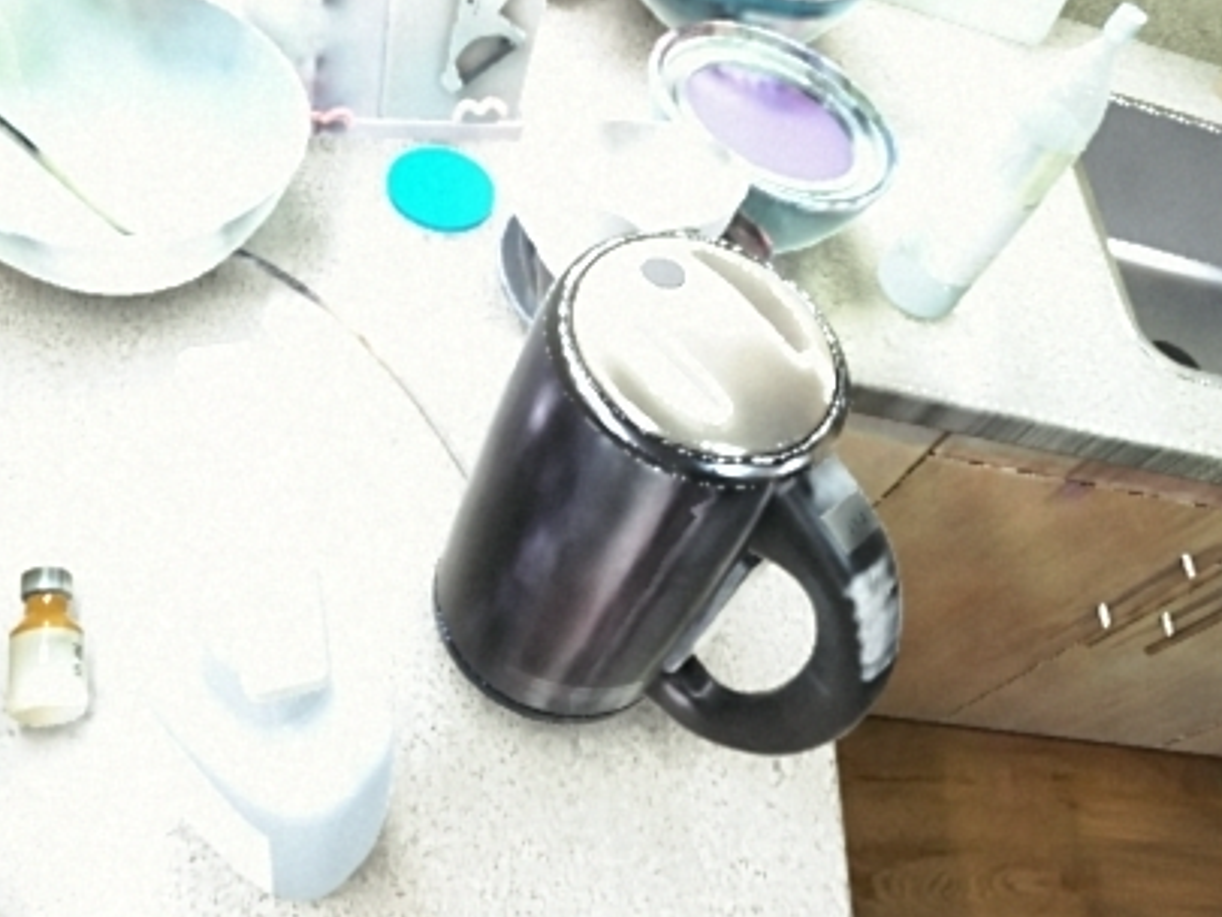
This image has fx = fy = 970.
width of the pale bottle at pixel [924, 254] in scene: 61 millimetres
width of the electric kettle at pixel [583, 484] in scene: 170 millimetres
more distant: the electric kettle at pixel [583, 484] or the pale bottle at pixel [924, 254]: the pale bottle
